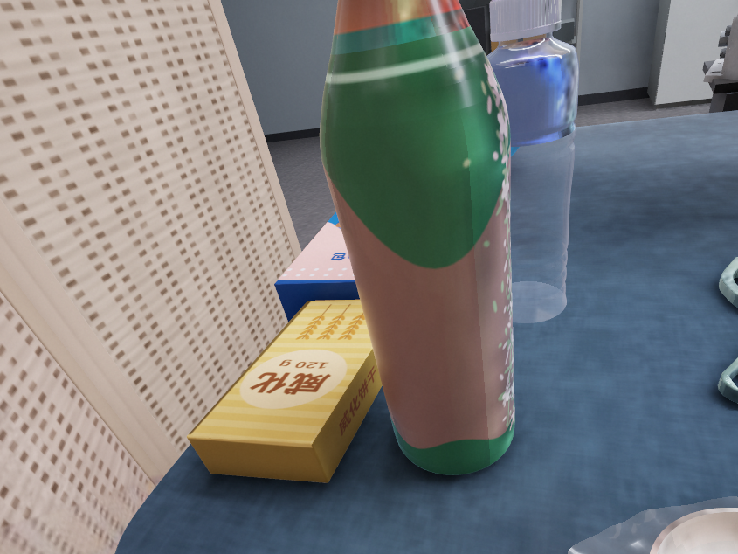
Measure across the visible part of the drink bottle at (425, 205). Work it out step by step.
Actual size ≈ 5.8 cm
Opposite edges: (334, 207), (509, 204)
Apparent size = √((509 − 334)² + (207 − 204)²) = 175 px
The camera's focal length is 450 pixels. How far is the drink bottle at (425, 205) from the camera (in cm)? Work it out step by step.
Distance from the camera = focal length × actual size / apparent size = 450 × 5.8 / 175 = 14.9 cm
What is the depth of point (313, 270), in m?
0.317
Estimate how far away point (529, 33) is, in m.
0.210
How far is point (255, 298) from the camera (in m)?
0.794
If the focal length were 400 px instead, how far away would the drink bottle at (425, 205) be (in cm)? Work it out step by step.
Distance from the camera = focal length × actual size / apparent size = 400 × 5.8 / 175 = 13.3 cm
